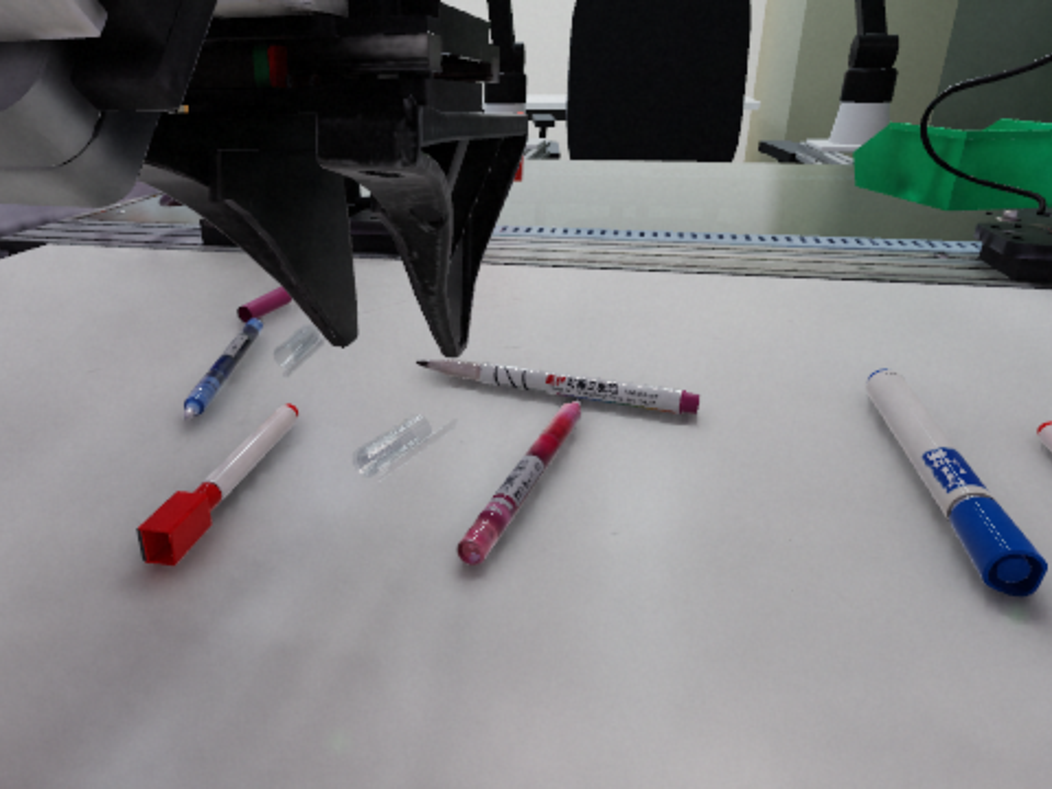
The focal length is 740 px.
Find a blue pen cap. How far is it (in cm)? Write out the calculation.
Location: (1013, 566)
Edges: (975, 565), (1019, 528)
Size in pixels = sqrt((1019 - 975)^2 + (565 - 528)^2) = 57 px
Real size ≈ 1.7 cm
Depth = focal length * real size / size in pixels = 740 * 1.7 / 57 = 22.1 cm
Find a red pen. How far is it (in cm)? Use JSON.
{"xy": [476, 546], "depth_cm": 23.1}
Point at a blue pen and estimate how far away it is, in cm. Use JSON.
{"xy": [204, 389], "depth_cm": 34.2}
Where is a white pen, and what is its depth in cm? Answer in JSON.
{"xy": [930, 461], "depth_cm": 26.8}
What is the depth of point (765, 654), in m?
0.200
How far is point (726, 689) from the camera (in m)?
0.189
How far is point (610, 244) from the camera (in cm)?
63.4
